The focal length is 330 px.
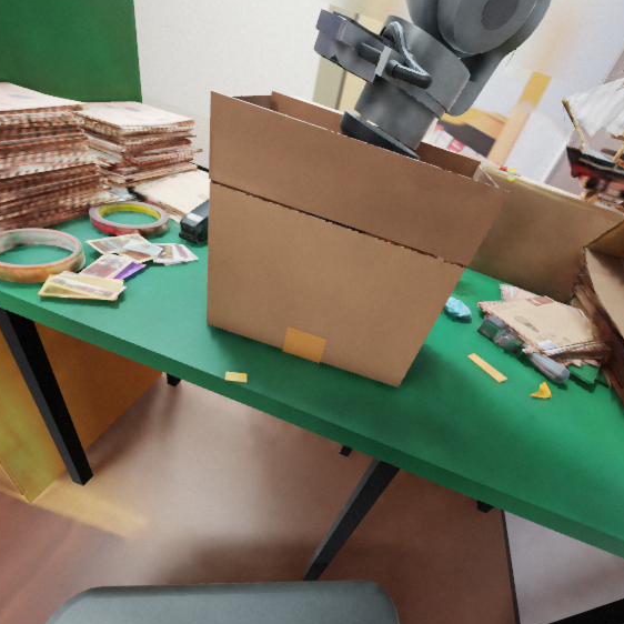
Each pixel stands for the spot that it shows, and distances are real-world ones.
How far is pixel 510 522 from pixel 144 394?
123.8cm

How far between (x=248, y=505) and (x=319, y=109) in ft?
3.08

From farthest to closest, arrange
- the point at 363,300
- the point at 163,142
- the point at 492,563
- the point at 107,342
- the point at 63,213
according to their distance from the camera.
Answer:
1. the point at 492,563
2. the point at 163,142
3. the point at 63,213
4. the point at 107,342
5. the point at 363,300

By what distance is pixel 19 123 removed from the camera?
40.9 cm

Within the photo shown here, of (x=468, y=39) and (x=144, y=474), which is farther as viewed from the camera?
(x=144, y=474)

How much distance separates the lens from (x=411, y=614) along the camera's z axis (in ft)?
2.49

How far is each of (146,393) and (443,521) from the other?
1.03 metres

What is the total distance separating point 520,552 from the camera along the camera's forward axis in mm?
868

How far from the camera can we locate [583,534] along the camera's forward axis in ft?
0.89

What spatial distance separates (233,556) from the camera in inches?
31.51

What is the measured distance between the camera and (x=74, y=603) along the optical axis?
51.9cm

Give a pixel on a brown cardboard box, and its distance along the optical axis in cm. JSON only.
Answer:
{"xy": [272, 149], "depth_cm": 25.5}

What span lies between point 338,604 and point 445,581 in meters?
0.46

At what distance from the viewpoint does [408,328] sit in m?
0.31

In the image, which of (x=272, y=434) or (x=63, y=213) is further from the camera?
(x=272, y=434)

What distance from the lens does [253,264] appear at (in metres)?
0.31

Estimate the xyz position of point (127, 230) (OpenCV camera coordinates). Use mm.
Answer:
(-243, -108, 471)

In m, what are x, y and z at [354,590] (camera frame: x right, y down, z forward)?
(0.083, 0.516, 0.581)
